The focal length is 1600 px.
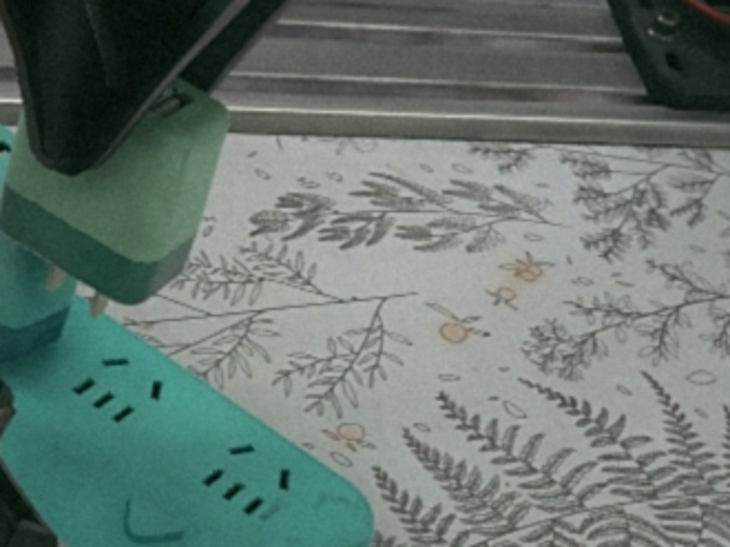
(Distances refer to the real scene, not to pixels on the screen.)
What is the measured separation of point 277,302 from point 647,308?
127mm

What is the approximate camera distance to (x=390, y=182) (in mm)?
546

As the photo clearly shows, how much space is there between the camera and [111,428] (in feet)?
1.322

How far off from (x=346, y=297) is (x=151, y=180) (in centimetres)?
17.0

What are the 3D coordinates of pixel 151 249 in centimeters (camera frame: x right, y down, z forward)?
(-4.7, -0.5, 35.1)

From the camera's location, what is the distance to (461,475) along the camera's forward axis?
46.7 cm

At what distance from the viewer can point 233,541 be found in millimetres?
387

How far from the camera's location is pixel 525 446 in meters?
0.480

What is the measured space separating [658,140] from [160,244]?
30.9 centimetres

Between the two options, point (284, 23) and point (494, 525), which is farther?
point (284, 23)

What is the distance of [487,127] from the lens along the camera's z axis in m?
0.589

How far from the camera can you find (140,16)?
12.53 inches

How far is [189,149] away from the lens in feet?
1.114

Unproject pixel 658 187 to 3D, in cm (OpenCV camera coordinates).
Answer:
(10.5, -3.1, 57.9)

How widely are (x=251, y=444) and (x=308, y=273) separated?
103mm

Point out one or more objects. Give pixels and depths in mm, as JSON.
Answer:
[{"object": "green plug", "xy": [129, 226], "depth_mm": 349}]
